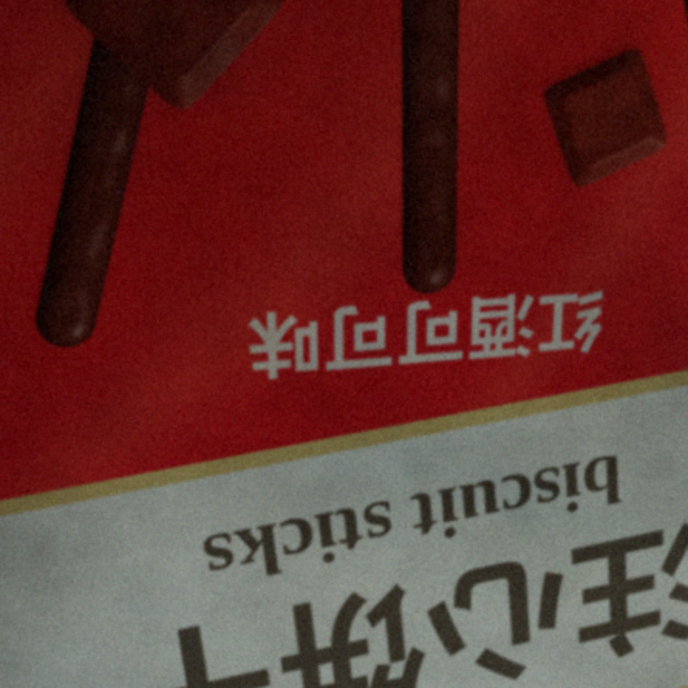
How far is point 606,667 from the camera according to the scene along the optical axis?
0.12 metres

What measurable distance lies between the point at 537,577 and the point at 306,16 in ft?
0.18

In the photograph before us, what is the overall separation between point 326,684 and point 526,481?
26 millimetres

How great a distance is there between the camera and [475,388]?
102 mm

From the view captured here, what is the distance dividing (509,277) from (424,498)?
2.1 cm

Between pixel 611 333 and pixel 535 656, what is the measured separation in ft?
0.11

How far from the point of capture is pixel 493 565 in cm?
10.8

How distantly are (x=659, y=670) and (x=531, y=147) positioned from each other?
0.06m

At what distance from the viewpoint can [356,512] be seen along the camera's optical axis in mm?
103

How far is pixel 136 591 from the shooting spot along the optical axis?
0.10 metres

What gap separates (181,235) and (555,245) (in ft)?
0.10

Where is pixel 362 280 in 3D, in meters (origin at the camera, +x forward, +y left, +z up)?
(0.097, -0.002, 0.005)

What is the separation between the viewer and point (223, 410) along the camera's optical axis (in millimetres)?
98

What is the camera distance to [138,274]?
0.303 feet

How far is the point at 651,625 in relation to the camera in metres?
0.12

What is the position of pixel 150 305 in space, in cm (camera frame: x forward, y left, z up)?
(9.3, 1.6, 0.3)

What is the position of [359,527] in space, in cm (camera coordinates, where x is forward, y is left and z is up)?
(10.4, -0.1, -1.6)

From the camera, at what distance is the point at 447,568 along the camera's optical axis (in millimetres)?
107
